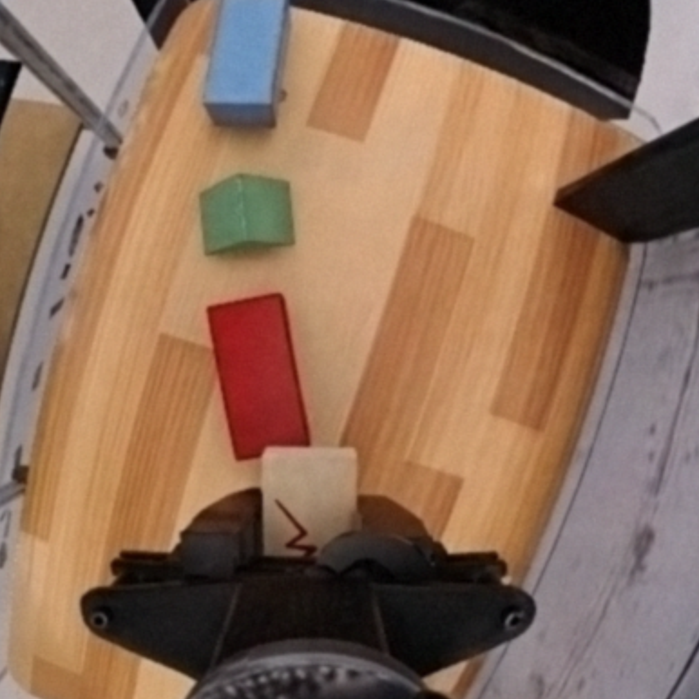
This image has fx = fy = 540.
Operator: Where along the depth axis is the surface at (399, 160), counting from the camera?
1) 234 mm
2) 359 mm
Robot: 1
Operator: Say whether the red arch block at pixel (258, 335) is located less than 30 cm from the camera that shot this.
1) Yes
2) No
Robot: 1
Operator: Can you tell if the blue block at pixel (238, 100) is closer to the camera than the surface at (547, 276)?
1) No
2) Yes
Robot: 2
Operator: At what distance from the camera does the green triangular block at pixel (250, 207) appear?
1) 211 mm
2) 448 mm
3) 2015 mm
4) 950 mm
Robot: 1
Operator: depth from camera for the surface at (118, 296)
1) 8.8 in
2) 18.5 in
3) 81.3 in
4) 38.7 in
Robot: 1
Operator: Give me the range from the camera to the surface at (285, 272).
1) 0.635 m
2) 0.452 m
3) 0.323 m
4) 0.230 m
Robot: 4
